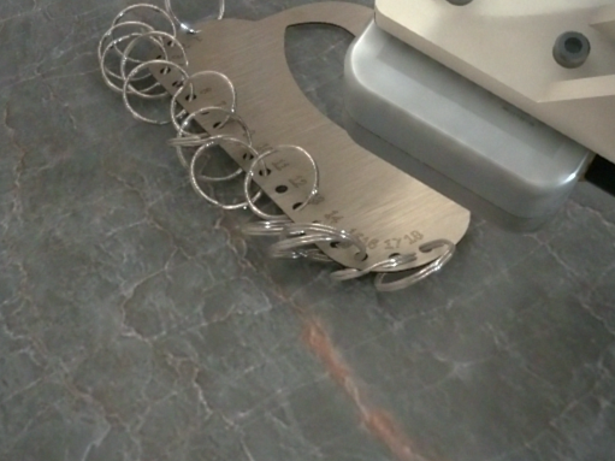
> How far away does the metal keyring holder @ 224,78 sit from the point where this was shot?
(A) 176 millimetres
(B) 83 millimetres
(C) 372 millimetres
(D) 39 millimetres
(C)
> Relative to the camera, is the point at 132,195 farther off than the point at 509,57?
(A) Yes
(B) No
(A)
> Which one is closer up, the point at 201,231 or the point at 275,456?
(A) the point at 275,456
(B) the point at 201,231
(A)
